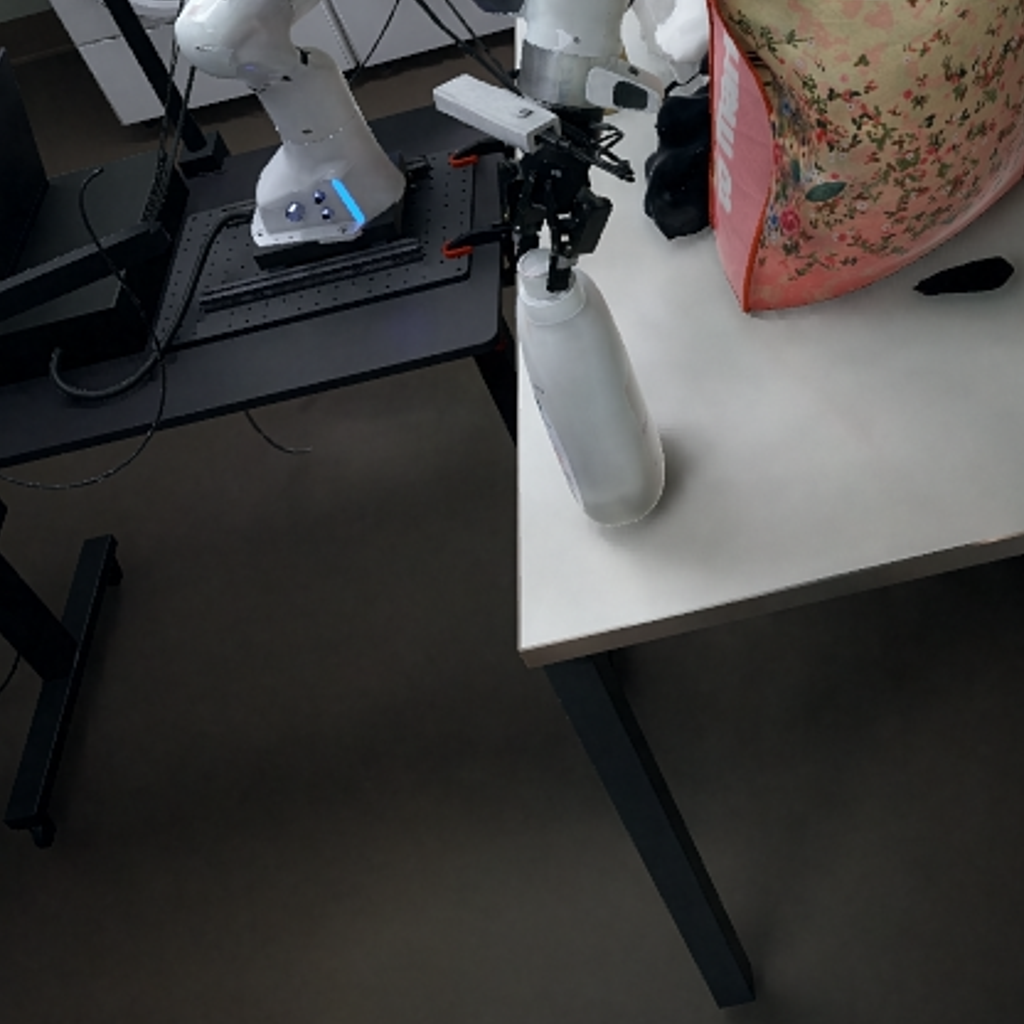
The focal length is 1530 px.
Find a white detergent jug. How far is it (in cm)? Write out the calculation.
Position in the image: (599, 427)
Endpoints: (541, 416), (637, 380)
Apparent span = √((637 − 541)² + (416 − 380)²) = 103 px
Actual span ≈ 10.1 cm
Distance from the camera = focal length × actual span / apparent span = 1530 × 10.1 / 103 = 150.0 cm
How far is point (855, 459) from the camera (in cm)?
158.9
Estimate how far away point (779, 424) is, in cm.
165.1
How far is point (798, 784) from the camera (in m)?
2.37
